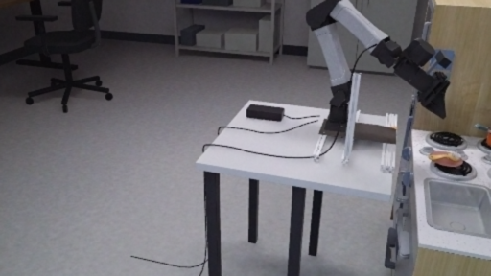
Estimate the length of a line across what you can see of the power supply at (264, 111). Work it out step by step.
Physical size ≈ 13.4 cm
Edge pixels: (246, 110), (283, 114)
Apparent size = √((283 - 246)² + (114 - 110)²) = 37 px
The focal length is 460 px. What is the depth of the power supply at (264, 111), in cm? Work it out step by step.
Depth = focal length · physical size / apparent size = 460 · 13.4 / 37 = 166.6 cm
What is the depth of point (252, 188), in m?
1.909
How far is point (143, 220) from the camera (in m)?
2.178
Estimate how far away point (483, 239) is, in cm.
111.2
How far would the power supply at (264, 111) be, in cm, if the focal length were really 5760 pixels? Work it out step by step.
Depth = focal length · physical size / apparent size = 5760 · 13.4 / 37 = 2086.1 cm
